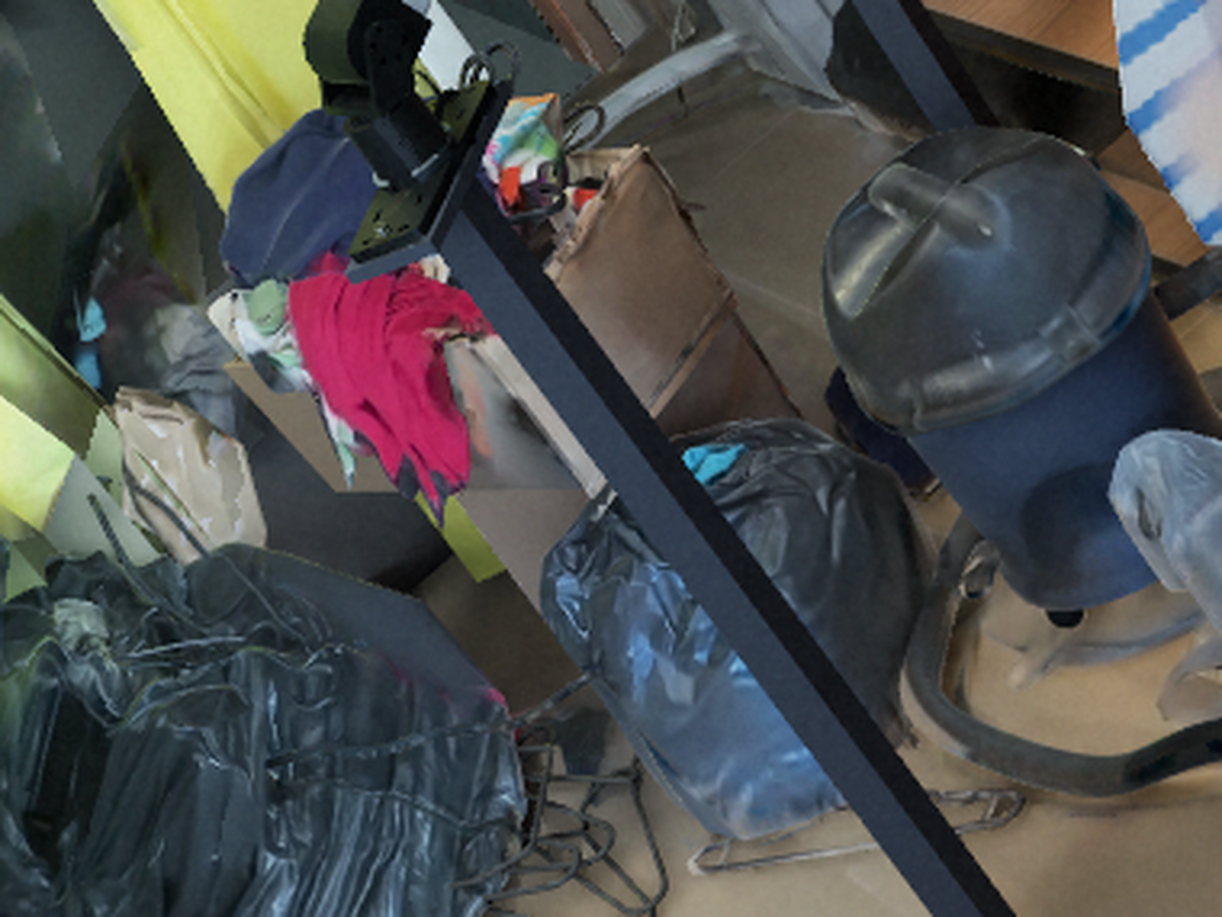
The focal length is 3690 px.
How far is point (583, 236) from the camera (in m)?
3.600
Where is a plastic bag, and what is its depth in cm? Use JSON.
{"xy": [1210, 519], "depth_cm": 331.0}
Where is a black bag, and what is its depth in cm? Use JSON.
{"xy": [281, 799], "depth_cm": 372.2}
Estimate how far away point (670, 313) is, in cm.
369.6
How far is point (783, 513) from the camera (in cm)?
357.2
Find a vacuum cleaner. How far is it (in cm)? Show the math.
Location: (963, 313)
Endpoints: (908, 148), (1149, 584)
Size in the image = √((1149 - 908)² + (584 - 148)²) = 498 px
Real size ≈ 46.8 cm
Depth = focal length · real size / size in the image = 3690 · 46.8 / 498 = 346.8 cm
